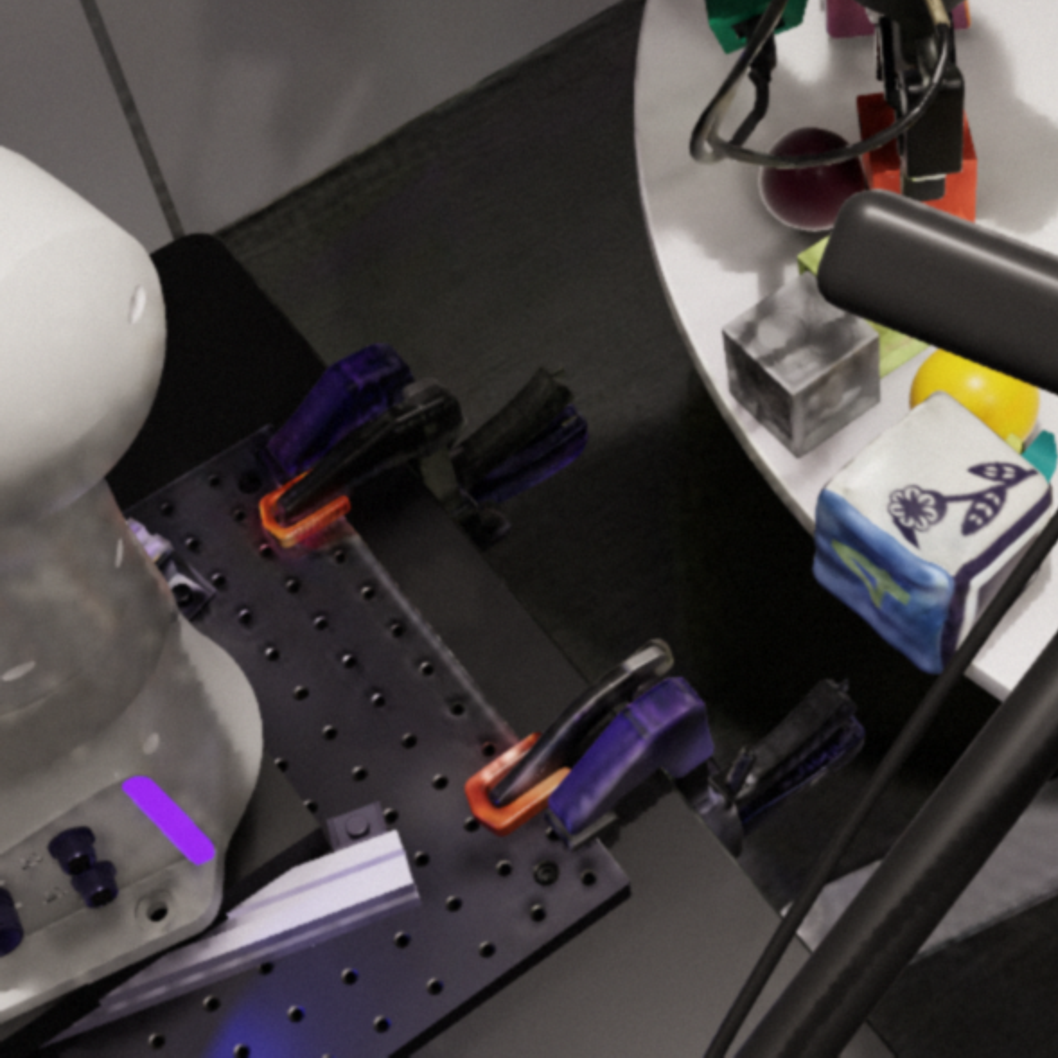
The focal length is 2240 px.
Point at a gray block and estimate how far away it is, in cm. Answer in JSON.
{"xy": [787, 369], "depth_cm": 106.1}
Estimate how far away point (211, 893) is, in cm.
89.1
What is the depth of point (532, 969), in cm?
92.4
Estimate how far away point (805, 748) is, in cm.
103.3
